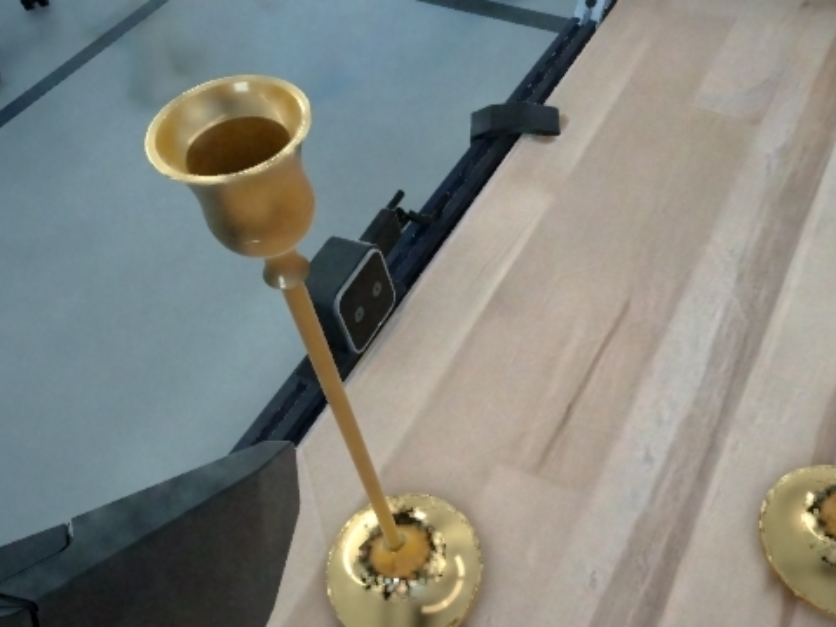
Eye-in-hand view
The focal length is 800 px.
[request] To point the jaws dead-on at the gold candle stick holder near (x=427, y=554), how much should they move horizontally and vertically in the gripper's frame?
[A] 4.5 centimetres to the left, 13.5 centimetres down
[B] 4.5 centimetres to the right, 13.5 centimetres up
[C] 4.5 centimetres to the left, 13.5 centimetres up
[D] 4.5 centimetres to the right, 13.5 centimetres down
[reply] A
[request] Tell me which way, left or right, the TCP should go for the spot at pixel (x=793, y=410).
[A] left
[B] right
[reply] B
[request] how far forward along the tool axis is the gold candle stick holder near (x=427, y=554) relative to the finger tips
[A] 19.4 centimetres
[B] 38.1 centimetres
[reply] A
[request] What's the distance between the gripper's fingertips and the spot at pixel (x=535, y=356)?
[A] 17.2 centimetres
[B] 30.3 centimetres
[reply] B
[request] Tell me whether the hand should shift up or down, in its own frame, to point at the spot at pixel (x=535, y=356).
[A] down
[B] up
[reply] A
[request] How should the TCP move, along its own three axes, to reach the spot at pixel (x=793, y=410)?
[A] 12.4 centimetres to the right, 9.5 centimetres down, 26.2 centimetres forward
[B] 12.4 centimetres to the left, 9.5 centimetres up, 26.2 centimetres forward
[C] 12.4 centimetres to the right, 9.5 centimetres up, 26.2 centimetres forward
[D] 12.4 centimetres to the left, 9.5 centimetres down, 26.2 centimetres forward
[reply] A
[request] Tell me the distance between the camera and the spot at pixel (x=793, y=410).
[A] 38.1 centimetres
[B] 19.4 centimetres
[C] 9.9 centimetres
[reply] A
